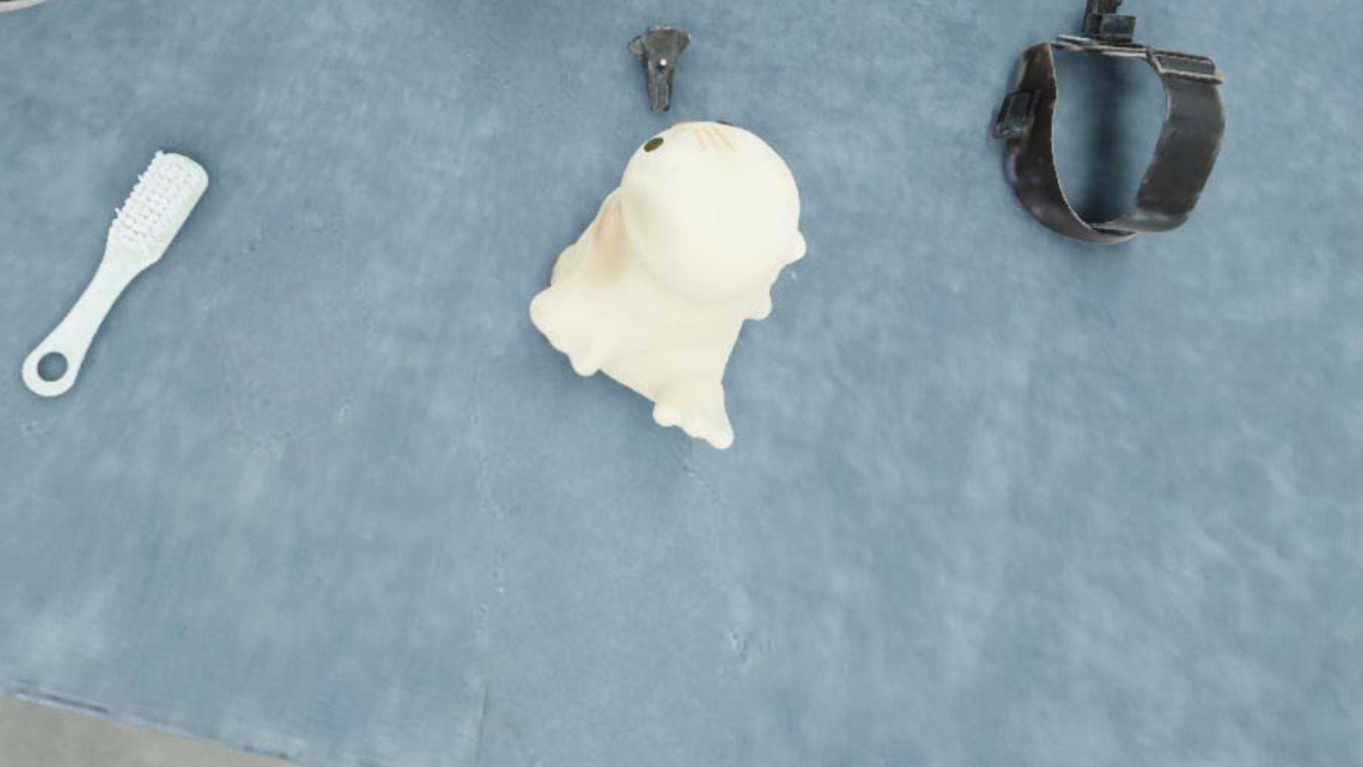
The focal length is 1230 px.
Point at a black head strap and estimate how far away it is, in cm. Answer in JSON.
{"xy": [1174, 163], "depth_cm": 72.1}
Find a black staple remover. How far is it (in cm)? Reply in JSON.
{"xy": [661, 43], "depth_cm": 79.3}
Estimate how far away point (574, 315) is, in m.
0.681
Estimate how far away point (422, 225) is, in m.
0.777
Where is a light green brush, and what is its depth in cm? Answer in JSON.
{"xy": [144, 228], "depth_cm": 73.8}
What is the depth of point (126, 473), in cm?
71.8
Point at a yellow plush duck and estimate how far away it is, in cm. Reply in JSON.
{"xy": [624, 318], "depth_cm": 67.2}
